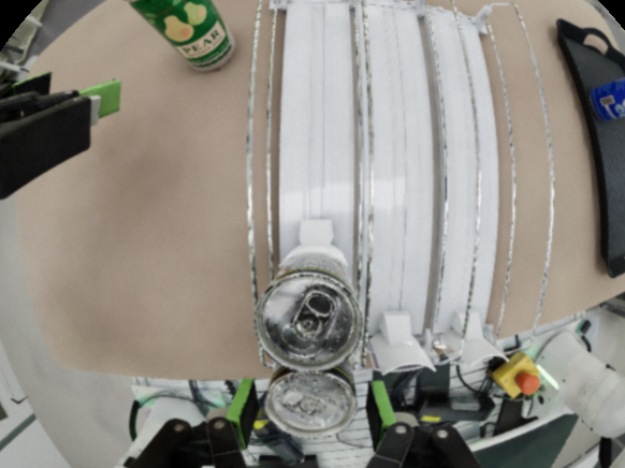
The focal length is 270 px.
- how much to nudge the hand left or right for the green can seen at (185, 9)
- left 9.3 cm
- Is the gripper going to be short of the point at (466, 163) even after moving 16 cm in the direction it points?
- no
- Give the lateral move that would center the gripper on the point at (483, 326).
- right 17.9 cm
- Which way should the end effector shift to line up with the point at (466, 163), left or right?
- right
- From the wrist camera view, how far is the point at (190, 374) from the fingertips?
- 20.0 cm
- Tell me the distance from the viewpoint to the green can seen at (185, 9).
- 10.8 cm
